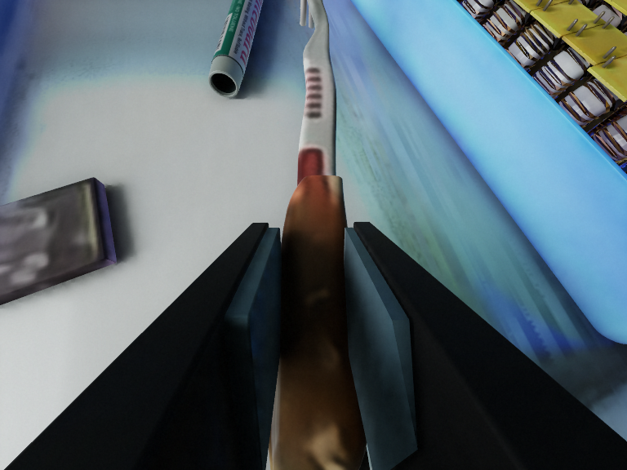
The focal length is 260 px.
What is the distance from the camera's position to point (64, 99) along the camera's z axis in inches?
5.43

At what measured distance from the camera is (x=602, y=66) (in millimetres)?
98

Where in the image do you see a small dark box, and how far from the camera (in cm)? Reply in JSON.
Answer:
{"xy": [46, 231], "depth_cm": 10.1}

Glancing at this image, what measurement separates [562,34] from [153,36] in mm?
209

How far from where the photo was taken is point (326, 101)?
0.282 feet

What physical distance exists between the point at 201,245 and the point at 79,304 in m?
0.048

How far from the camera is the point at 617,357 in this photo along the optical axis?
9.4cm

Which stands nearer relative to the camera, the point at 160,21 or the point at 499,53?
the point at 499,53

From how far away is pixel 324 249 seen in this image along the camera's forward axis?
6.9 cm

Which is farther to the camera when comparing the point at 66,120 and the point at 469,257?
the point at 66,120

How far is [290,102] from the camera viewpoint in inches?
5.51

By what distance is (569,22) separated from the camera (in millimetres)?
108

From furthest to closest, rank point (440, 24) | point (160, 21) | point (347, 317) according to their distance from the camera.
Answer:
point (160, 21) → point (440, 24) → point (347, 317)

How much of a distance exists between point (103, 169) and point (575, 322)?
20.8cm

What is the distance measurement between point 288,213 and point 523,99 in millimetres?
93

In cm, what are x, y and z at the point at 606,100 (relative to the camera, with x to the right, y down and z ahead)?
(10.9, -5.0, 9.7)

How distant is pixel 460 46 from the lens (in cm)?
10.9

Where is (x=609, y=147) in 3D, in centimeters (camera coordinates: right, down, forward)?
(11.3, -3.3, 9.9)
